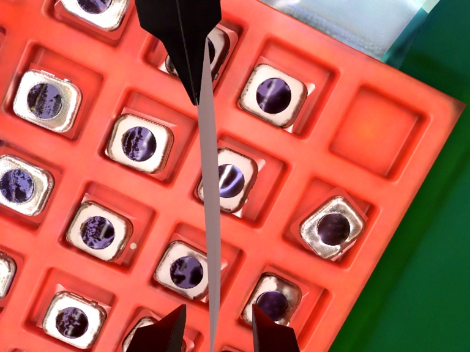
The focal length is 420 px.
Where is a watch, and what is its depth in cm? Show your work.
Location: (76, 312)
Edge pixels: (62, 340), (83, 294)
Apparent size = √((83 - 62)² + (340 - 294)²) = 51 px
Real size ≈ 3.9 cm
Distance = focal length × real size / apparent size = 420 × 3.9 / 51 = 32.1 cm
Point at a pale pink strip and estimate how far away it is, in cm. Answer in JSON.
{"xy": [207, 102], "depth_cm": 21.2}
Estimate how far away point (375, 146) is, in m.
0.321
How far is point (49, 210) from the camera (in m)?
0.313
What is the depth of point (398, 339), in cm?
35.8
